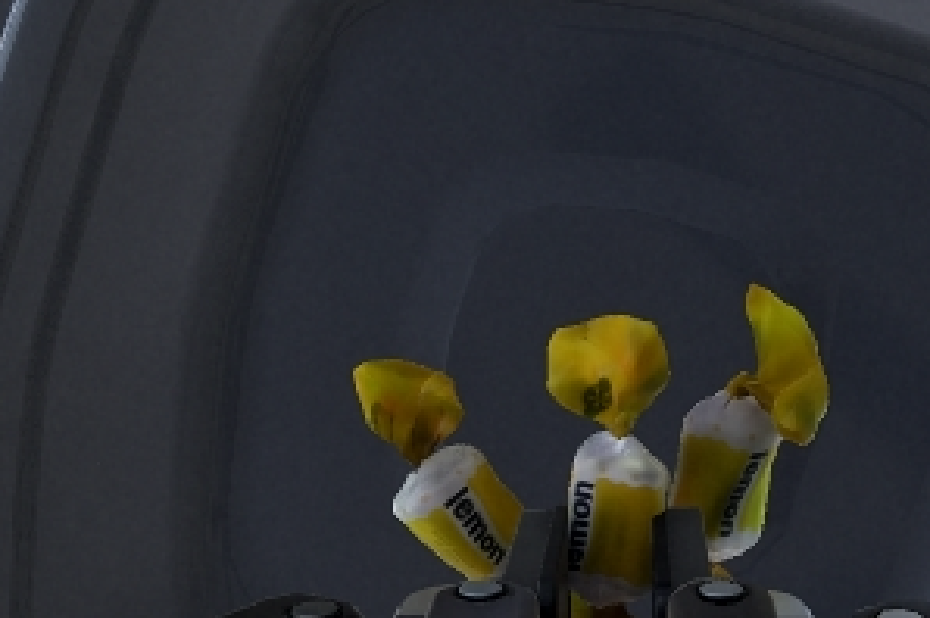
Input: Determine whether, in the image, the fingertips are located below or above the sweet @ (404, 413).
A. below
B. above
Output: A
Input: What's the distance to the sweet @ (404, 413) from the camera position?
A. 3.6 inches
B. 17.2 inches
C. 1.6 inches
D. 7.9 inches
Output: D
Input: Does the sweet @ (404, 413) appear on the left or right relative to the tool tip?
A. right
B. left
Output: B
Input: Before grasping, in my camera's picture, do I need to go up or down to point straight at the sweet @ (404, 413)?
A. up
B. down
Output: A
